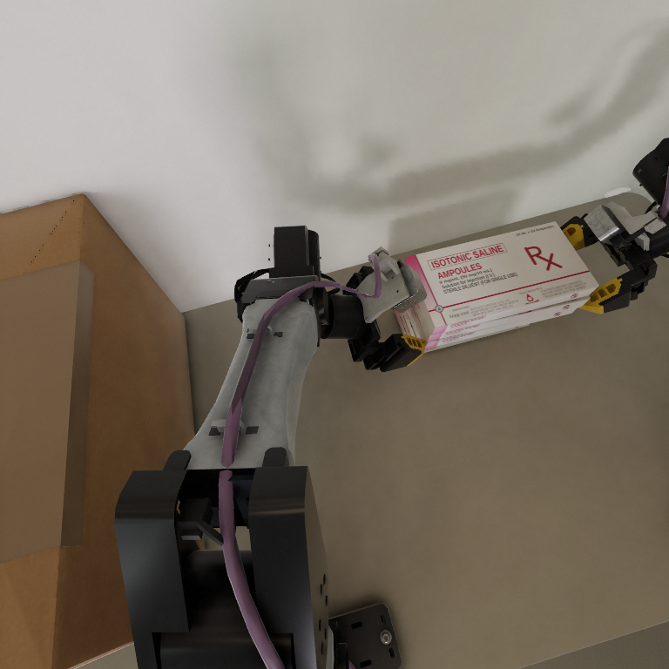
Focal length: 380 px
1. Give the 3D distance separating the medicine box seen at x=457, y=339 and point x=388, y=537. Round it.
Estimated: 31 cm.
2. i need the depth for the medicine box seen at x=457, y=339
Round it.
Estimated at 52 cm.
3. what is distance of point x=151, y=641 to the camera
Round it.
Looks like 18 cm.
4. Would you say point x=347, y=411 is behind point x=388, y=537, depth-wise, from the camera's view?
Yep.
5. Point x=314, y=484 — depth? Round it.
59 cm, roughly.
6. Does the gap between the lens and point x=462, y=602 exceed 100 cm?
Nope.
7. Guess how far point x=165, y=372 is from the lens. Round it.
Depth: 59 cm.
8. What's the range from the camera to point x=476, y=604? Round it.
51 cm.
